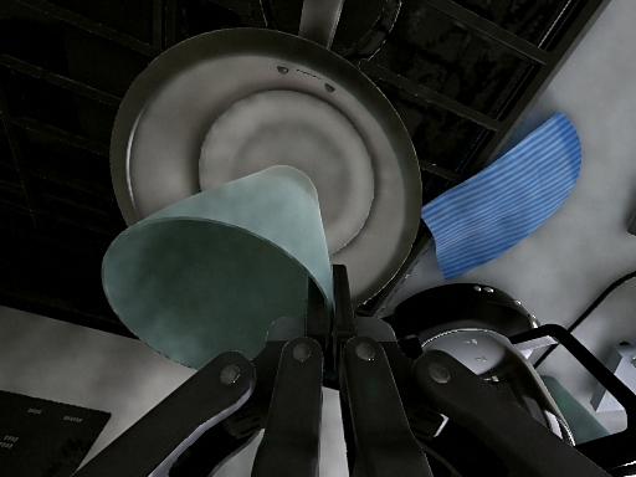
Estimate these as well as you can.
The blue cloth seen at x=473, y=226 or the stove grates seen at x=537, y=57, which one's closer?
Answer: The stove grates
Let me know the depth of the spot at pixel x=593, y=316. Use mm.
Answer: About 354 mm
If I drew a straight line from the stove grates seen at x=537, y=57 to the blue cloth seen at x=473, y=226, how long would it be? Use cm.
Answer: About 14.8 cm
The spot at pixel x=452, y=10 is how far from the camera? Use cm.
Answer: About 16.8 cm
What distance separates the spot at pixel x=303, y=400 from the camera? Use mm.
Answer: About 54 mm
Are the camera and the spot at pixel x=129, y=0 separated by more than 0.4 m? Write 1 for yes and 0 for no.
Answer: 0
